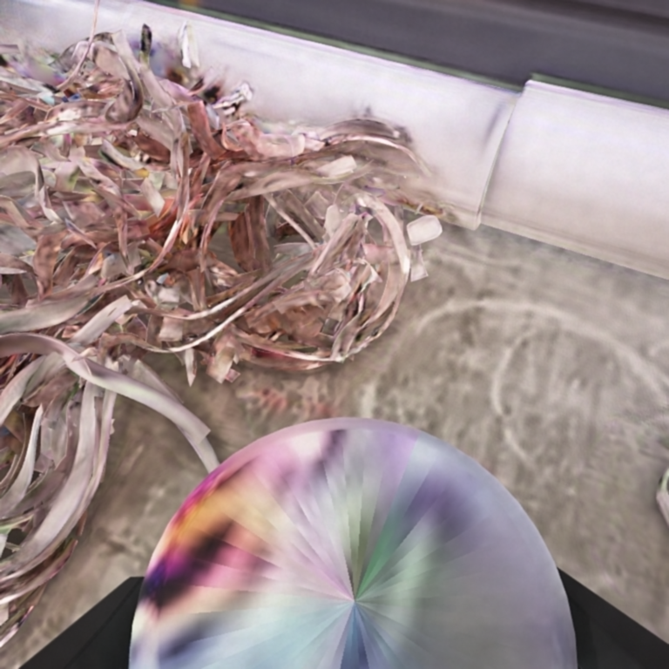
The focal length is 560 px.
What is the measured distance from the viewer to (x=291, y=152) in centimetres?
28.7

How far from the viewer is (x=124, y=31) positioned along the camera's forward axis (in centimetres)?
30.2

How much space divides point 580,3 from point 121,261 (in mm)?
298

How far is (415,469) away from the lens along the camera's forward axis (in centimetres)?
8.7

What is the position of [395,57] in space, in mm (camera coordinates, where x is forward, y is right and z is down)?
(392, 43, -195)

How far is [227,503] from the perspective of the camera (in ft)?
0.276

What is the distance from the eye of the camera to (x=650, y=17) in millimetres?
316

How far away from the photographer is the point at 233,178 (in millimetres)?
321

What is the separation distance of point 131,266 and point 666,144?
295 millimetres

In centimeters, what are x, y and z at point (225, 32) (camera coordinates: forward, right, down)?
(38.1, -7.5, -20.6)

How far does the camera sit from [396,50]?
0.388 metres

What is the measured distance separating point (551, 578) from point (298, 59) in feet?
1.176

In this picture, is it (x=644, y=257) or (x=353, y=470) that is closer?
(x=353, y=470)

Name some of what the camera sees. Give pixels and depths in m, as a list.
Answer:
- strip (132, 387): 0.262 m
- white roll (595, 201): 0.321 m

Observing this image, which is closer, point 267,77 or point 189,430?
point 189,430

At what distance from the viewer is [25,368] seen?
263mm

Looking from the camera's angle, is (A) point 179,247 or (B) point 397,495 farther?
(A) point 179,247

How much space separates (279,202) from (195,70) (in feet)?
0.379
